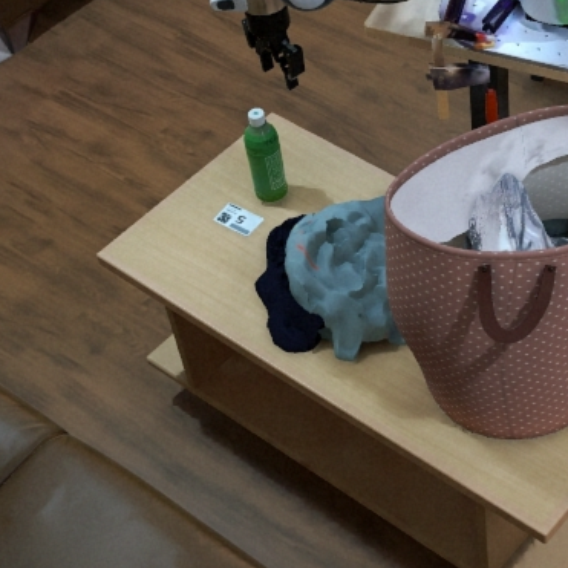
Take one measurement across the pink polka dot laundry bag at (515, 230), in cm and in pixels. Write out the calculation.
Actual span ≈ 53.3 cm
Edge pixels: (515, 115), (515, 440)
Apparent span = 440 - 115 = 325 px
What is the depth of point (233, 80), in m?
3.762
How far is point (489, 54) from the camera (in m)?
2.639
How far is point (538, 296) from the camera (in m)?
2.094
